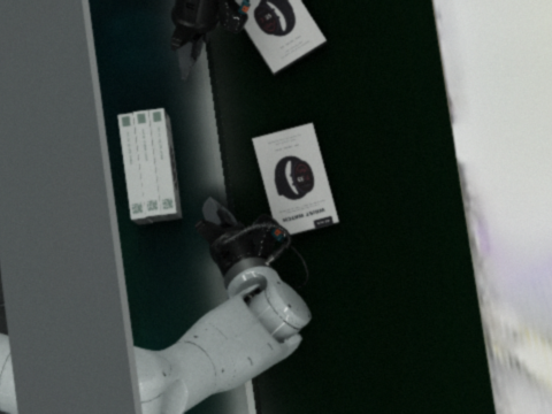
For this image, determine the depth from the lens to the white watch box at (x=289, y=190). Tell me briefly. About 2.20 m from the camera.
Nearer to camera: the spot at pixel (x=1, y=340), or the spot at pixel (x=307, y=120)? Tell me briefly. the spot at pixel (x=1, y=340)
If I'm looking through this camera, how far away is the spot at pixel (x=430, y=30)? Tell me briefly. Somewhere near 2.24 m.
